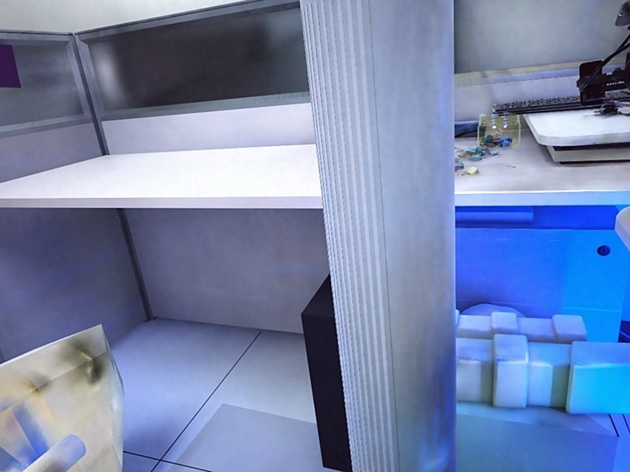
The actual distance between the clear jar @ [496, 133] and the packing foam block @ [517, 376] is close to 0.553m.
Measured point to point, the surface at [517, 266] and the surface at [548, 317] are 0.131m apart.
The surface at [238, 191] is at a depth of 0.928m.
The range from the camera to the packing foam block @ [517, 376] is 0.704m.
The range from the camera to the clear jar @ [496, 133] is 1.005m.
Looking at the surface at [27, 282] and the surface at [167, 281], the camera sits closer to the surface at [27, 282].
